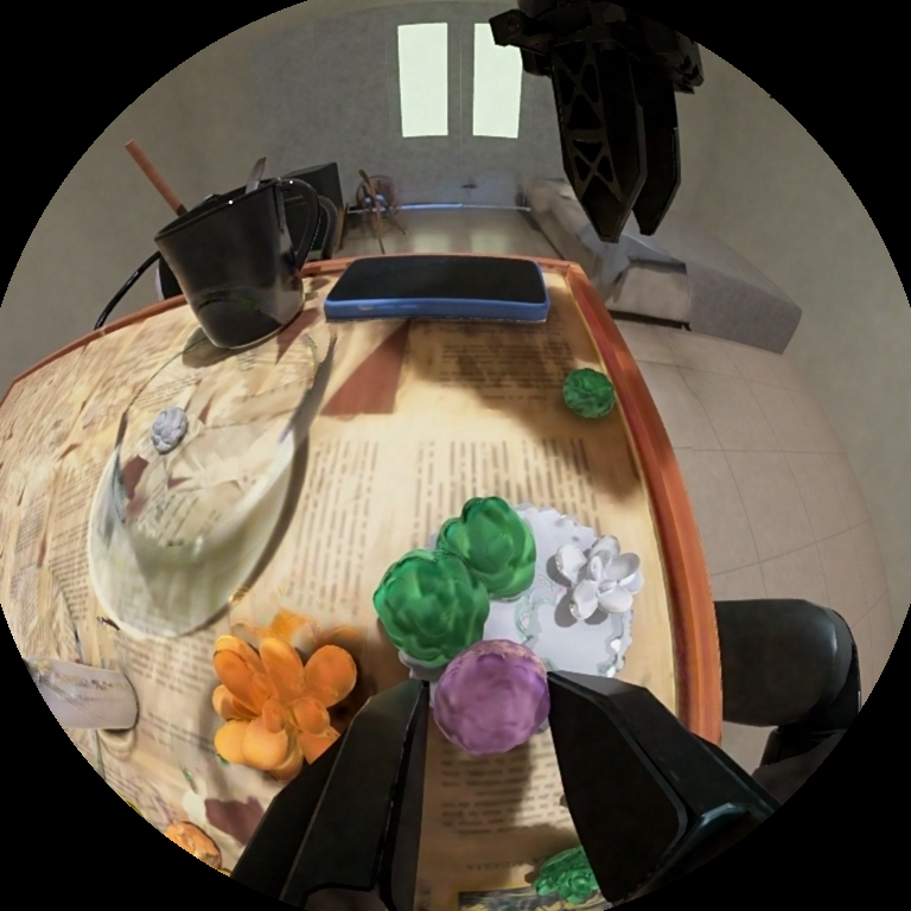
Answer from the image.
What's the distance from the claw tips to the blue cased phone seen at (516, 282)? (in cm) Round it. -> 20 cm
The green rosette seen at (596, 387) vs. the black mug seen at (257, 291) — which is nearer the gripper? -> The green rosette
Give the lateral move that would center the gripper on the small white succulent seen at (603, 572). (in cm) Round it. -> 3 cm right
